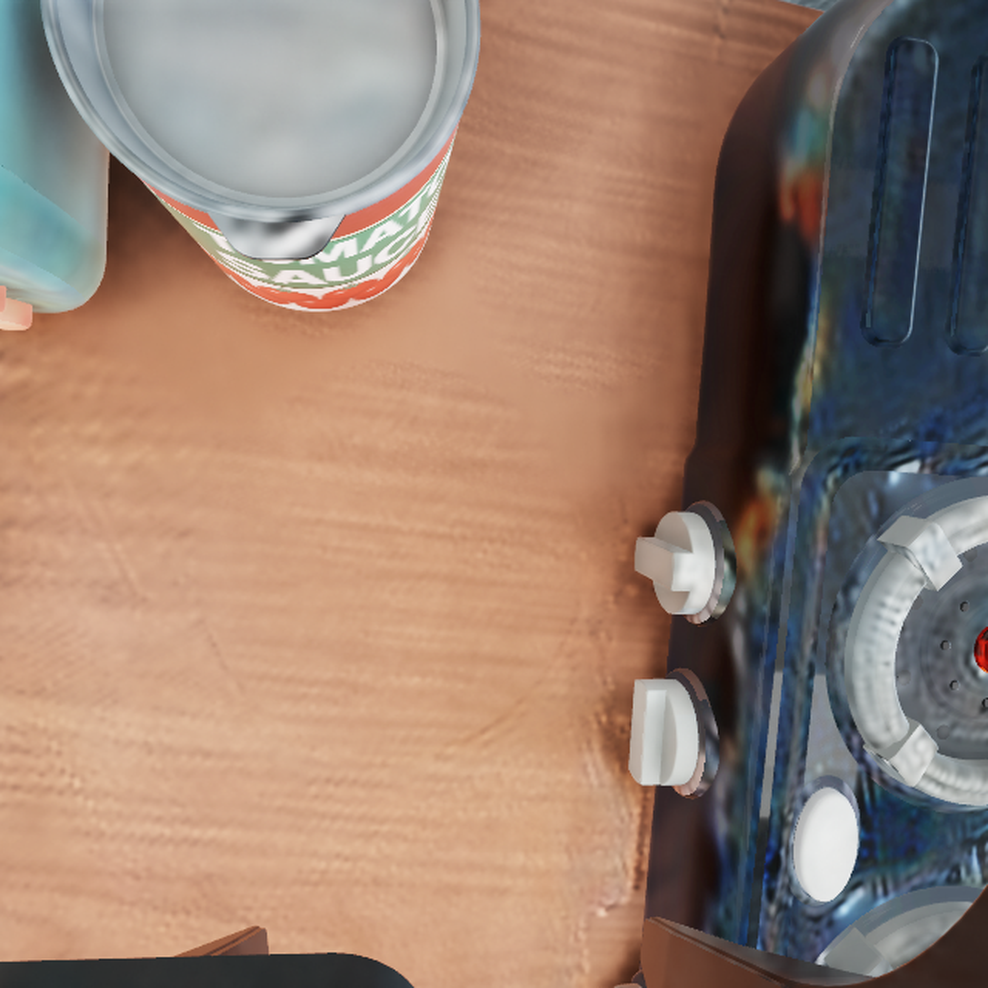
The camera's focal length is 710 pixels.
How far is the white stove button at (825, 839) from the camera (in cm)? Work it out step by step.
Actual size ≈ 2.9 cm
Edge pixels: (818, 899), (832, 789)
Size in pixels = √((832 − 818)² + (899 − 789)²) = 111 px
Depth = focal length × actual size / size in pixels = 710 × 2.9 / 111 = 18.5 cm
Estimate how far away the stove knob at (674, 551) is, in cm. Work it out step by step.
Actual size ≈ 2.8 cm
Edge pixels: (674, 512), (674, 614)
Size in pixels = 614 − 512 = 102 px
Depth = focal length × actual size / size in pixels = 710 × 2.8 / 102 = 19.5 cm
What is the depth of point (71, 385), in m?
0.18
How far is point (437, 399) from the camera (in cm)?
20.0
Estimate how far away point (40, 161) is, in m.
0.11
